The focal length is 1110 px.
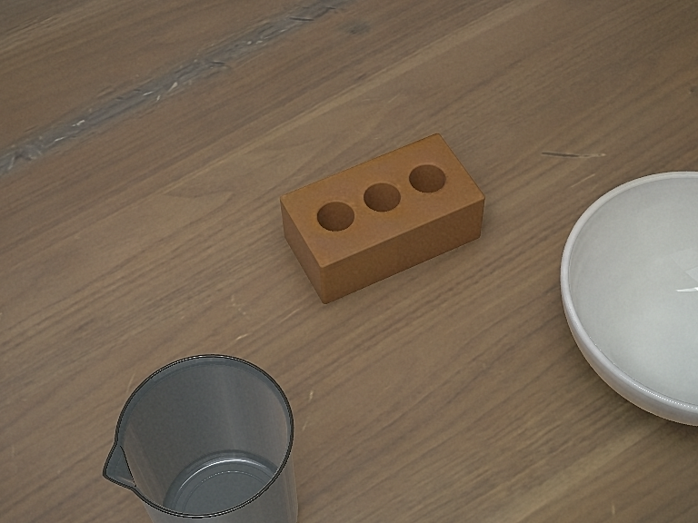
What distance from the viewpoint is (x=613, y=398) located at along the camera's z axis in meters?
0.581

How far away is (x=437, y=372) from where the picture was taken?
1.942ft

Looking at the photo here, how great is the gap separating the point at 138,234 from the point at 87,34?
176 mm

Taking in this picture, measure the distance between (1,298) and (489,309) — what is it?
27.5 centimetres

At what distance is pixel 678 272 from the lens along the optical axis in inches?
23.85

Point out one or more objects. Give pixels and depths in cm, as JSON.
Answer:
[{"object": "brown block", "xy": [375, 231], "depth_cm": 59.8}, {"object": "measuring cup", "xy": [170, 428], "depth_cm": 52.1}]

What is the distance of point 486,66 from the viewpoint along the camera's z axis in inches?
28.28

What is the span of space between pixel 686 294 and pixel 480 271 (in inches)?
4.45

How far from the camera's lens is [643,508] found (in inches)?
21.49

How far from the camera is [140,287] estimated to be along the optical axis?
24.72 inches

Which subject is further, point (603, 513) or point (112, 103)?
point (112, 103)

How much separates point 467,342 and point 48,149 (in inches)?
11.36

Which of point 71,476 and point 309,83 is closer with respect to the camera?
point 71,476

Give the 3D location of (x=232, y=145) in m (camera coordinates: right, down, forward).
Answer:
(-0.072, -0.072, 0.686)

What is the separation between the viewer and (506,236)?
64.1 cm

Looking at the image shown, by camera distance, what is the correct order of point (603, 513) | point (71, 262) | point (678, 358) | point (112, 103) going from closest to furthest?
1. point (603, 513)
2. point (678, 358)
3. point (71, 262)
4. point (112, 103)

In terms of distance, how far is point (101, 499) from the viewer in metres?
0.556

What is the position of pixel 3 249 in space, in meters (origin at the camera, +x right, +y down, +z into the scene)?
(-0.201, -0.007, 0.645)
